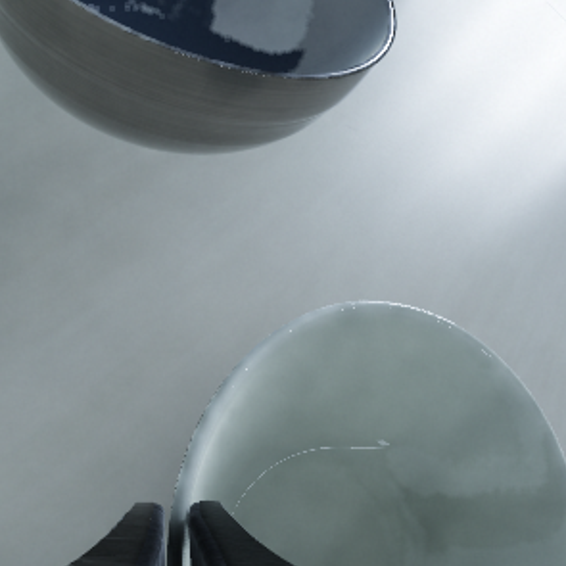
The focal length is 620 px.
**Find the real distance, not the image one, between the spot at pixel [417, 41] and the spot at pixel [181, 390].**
32.2 cm

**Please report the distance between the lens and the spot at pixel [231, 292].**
23.7 cm

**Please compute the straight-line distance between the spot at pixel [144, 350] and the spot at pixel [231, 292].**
4.4 cm

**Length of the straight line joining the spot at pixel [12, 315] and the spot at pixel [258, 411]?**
8.8 cm

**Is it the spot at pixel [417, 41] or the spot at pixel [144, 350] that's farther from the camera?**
the spot at pixel [417, 41]

